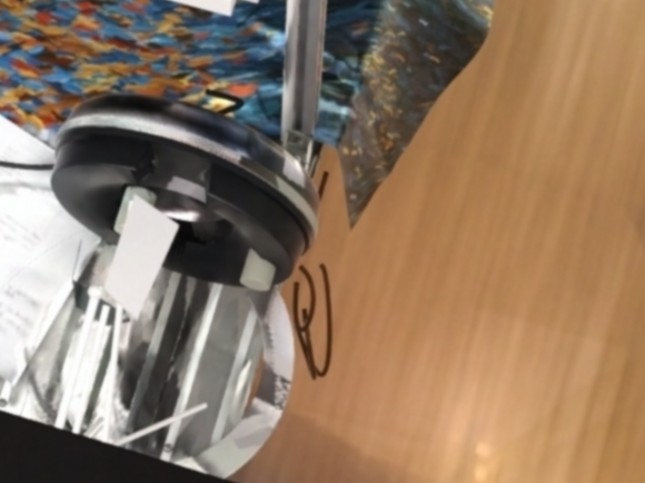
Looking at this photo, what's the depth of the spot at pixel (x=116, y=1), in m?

3.71

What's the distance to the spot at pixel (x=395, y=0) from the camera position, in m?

3.75

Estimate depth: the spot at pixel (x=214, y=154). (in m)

3.38

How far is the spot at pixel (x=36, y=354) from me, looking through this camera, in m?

3.59

